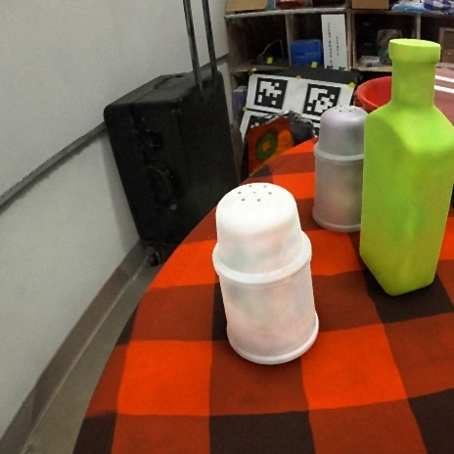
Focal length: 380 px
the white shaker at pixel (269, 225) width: 0.035m
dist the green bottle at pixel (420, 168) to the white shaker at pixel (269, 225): 0.066m
